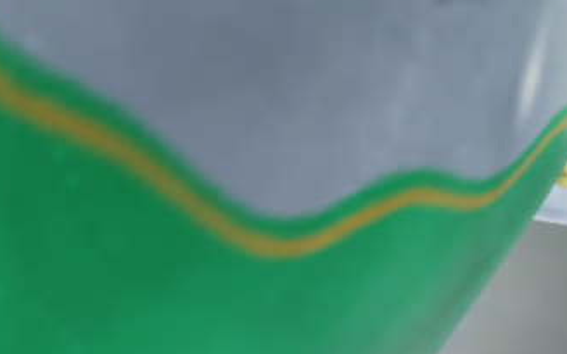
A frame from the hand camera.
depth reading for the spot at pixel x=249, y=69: 0.076 m.
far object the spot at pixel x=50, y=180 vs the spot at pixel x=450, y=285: The spot at pixel x=450, y=285.
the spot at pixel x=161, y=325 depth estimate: 0.085 m.
